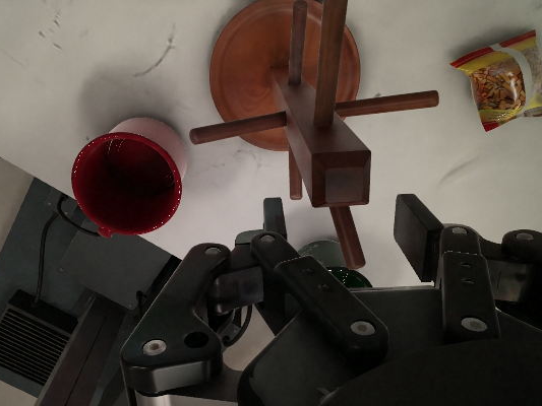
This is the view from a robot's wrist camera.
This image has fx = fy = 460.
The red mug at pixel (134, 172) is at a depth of 49.9 cm.
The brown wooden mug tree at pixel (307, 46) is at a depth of 44.4 cm.
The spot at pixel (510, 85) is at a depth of 43.6 cm.
